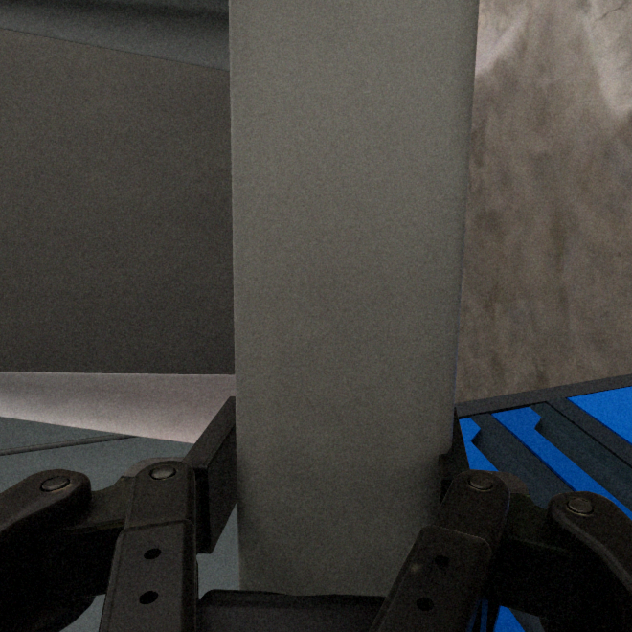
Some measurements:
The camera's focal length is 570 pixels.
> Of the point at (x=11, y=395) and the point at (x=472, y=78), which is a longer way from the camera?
point at (x=11, y=395)
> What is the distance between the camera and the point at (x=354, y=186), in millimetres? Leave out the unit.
117
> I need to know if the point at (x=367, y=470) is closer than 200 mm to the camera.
Yes.
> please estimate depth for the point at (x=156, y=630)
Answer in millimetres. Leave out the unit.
81
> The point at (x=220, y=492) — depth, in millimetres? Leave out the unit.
140
